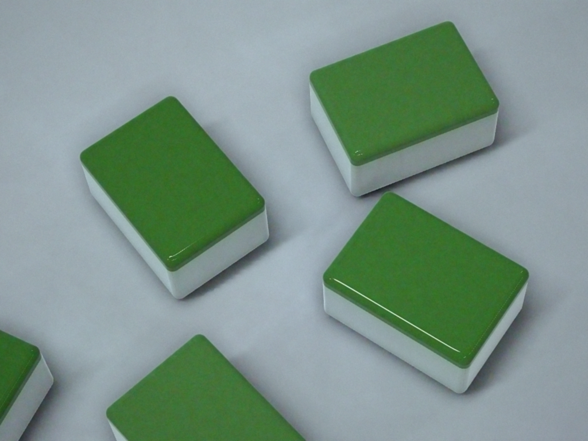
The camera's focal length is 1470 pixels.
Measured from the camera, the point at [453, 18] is 51.8cm away.
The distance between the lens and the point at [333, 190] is 48.7cm.
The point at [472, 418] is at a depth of 44.7cm.
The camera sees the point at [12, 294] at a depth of 47.3cm.
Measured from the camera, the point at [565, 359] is 45.5cm away.
